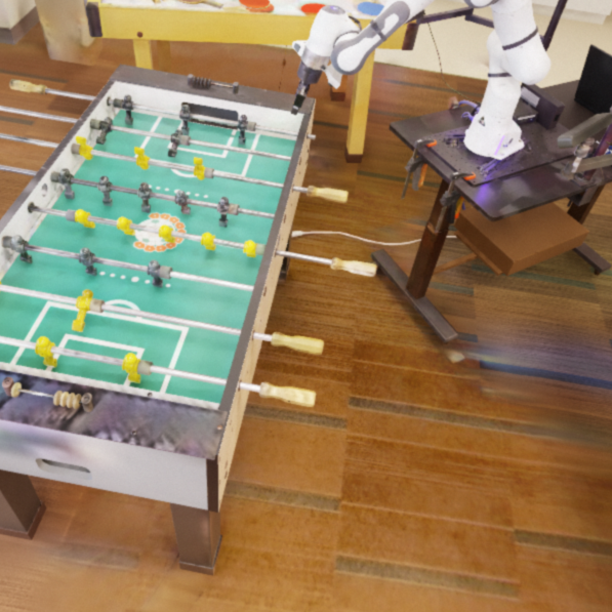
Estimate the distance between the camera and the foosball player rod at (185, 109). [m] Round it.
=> 2.0 m.
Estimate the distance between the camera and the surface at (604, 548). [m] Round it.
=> 2.1 m.
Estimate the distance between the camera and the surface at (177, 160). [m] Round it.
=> 2.0 m.
